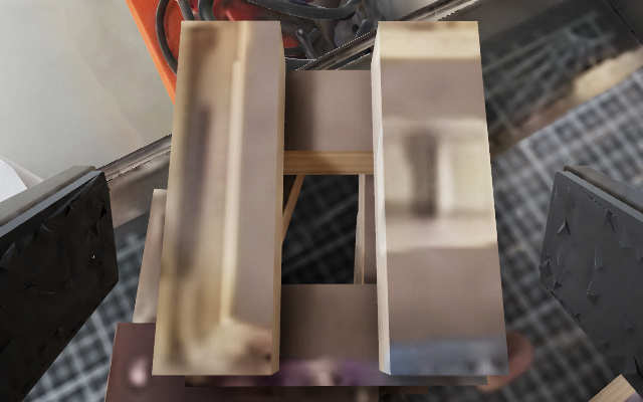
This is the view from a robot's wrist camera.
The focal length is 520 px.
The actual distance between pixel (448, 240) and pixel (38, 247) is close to 65 mm.
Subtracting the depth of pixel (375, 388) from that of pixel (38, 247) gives -47 mm.
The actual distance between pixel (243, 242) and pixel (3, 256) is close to 39 mm.
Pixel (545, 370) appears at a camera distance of 153 mm.
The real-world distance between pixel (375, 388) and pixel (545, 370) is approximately 65 mm.
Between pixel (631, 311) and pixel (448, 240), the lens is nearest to pixel (631, 311).
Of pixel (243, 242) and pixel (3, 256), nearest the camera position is pixel (3, 256).
